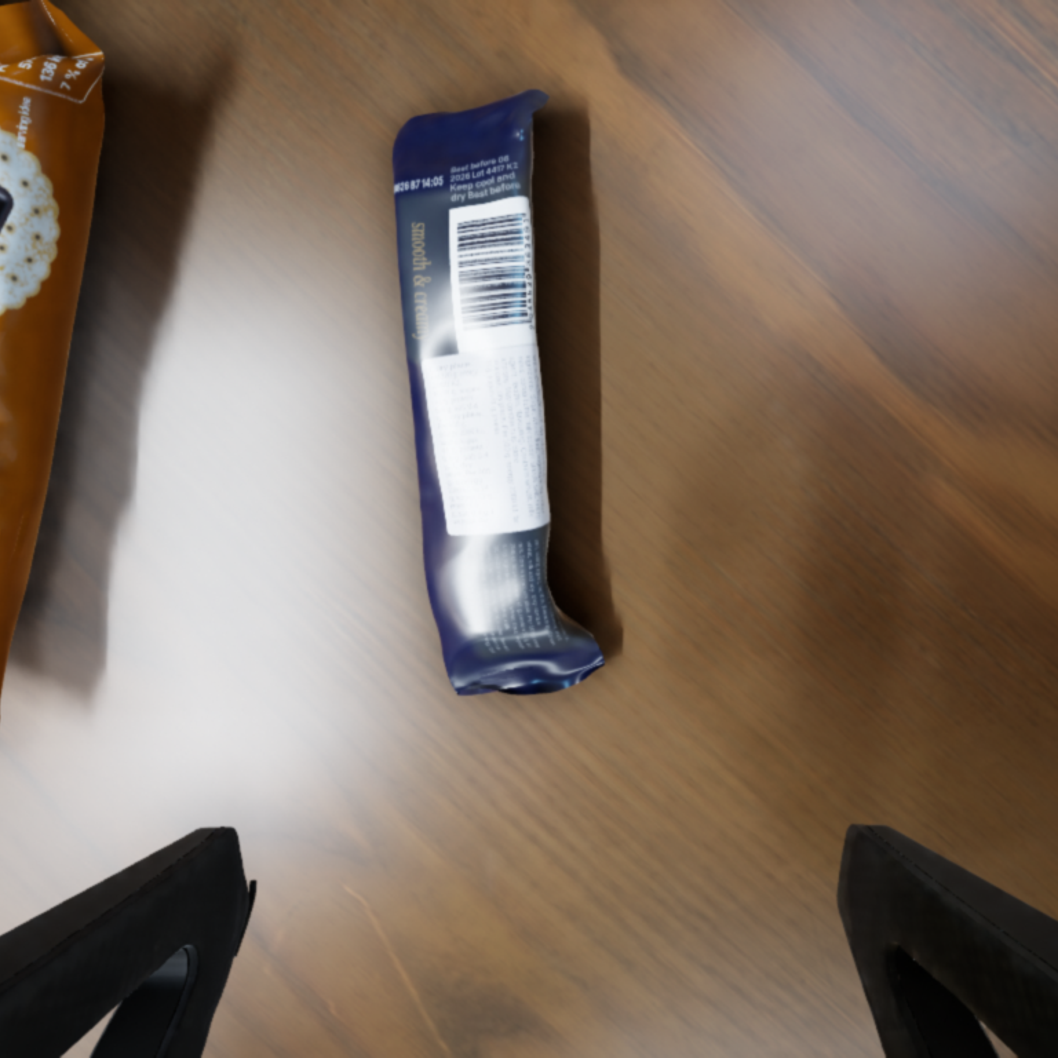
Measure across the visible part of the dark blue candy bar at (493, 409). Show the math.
Real span: about 14.1 cm
Edges: (464, 110), (522, 695)
Apparent span = sqrt((522 - 464)^2 + (695 - 110)^2) = 588 px
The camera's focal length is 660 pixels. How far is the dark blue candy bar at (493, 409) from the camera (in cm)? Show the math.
Distance = focal length * real span / apparent span = 660 * 14.1 / 588 = 15.8 cm
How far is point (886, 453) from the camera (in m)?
0.161
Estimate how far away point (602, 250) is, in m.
0.163
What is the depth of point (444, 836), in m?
0.191
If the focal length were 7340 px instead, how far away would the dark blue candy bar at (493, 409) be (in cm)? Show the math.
Distance = focal length * real span / apparent span = 7340 * 14.1 / 588 = 176.0 cm
